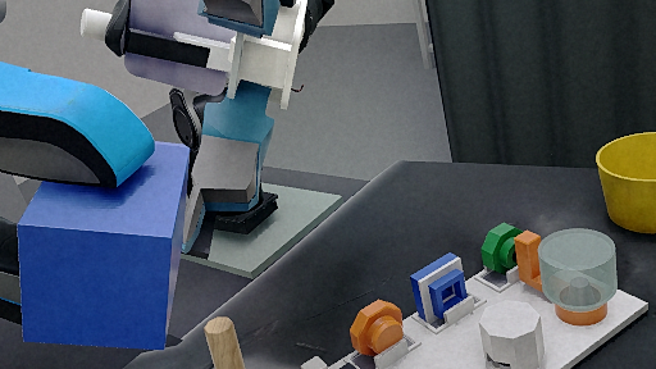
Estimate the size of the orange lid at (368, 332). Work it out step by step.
Actual size ≈ 4.6 cm
Edge pixels: (352, 343), (400, 312)
Size in the image = √((400 - 352)² + (343 - 312)²) = 57 px
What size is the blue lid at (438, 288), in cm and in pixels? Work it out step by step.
Actual size ≈ 4.7 cm
Edge pixels: (415, 303), (463, 274)
Size in the image = √((463 - 415)² + (303 - 274)²) = 56 px
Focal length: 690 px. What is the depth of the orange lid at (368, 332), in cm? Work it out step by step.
Distance from the camera = focal length · actual size / size in the image = 690 · 4.6 / 57 = 55.7 cm
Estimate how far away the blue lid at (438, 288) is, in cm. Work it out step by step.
Distance from the camera = focal length · actual size / size in the image = 690 · 4.7 / 56 = 57.9 cm
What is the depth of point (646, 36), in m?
1.284
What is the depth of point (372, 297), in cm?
64.6
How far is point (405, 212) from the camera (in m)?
0.772
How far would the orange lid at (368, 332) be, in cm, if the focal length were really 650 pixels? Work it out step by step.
Distance from the camera = focal length · actual size / size in the image = 650 · 4.6 / 57 = 52.5 cm
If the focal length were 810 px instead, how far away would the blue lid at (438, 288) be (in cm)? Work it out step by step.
Distance from the camera = focal length · actual size / size in the image = 810 · 4.7 / 56 = 68.0 cm
